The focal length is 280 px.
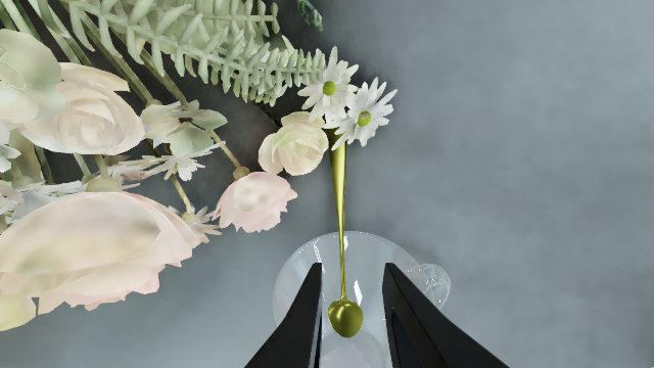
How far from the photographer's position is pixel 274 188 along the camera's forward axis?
0.423 ft

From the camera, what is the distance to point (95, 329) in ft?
0.75

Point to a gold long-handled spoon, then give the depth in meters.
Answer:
(345, 326), 0.209 meters

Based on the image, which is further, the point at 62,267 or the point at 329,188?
the point at 329,188

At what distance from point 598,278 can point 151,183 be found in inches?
11.99

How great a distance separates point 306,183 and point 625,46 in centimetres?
15.9

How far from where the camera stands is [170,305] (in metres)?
0.21

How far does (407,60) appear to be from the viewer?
0.416ft

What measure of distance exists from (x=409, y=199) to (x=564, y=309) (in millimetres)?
174

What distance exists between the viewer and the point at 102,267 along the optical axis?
3.37 inches

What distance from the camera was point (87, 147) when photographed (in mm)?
87

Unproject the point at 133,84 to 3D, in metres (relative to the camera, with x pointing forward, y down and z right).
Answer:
(0.109, -0.038, -0.075)

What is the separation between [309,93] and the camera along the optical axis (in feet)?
0.36

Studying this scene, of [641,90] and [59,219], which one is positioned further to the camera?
[641,90]

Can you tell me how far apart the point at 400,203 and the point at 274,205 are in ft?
0.25

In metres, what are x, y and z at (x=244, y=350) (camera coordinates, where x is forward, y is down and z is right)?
(0.247, 0.145, -0.072)

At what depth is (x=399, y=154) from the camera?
15.1 cm

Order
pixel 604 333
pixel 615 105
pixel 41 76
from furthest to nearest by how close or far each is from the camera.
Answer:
pixel 604 333 > pixel 615 105 > pixel 41 76
